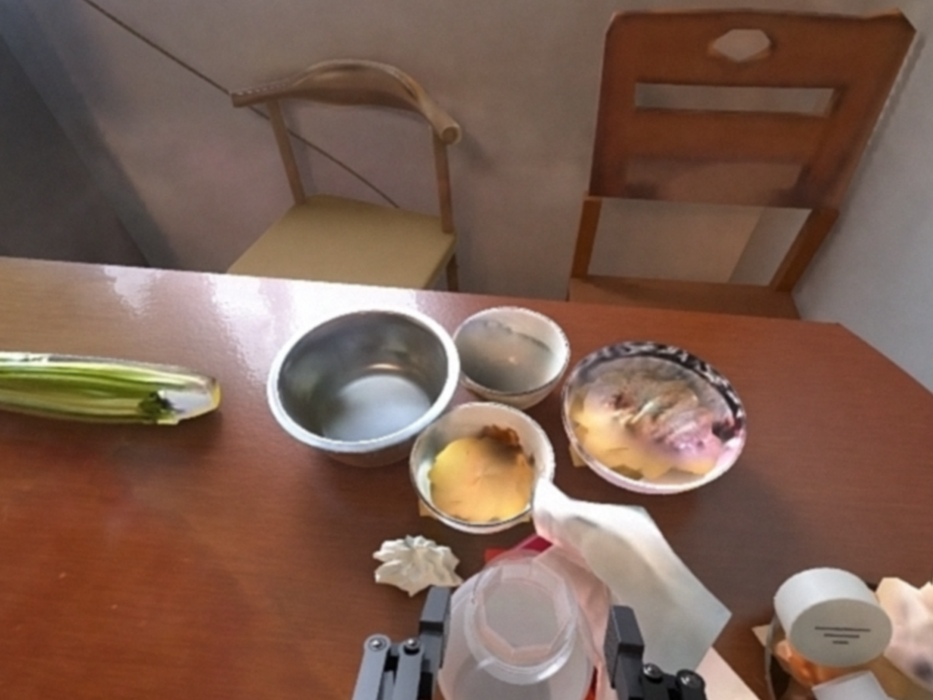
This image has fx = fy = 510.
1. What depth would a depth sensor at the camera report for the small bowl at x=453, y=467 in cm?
42.7 cm
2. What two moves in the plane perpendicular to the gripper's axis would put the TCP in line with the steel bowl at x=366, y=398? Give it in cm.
left 16.2 cm, then down 3.1 cm
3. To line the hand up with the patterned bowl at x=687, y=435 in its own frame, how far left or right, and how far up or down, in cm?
right 13.7 cm, then down 3.7 cm
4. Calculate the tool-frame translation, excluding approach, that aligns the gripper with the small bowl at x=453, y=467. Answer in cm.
left 6.1 cm, then down 6.1 cm
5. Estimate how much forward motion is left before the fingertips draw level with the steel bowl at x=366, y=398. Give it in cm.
33.8 cm
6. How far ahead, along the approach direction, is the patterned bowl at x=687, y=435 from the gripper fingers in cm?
28.1 cm
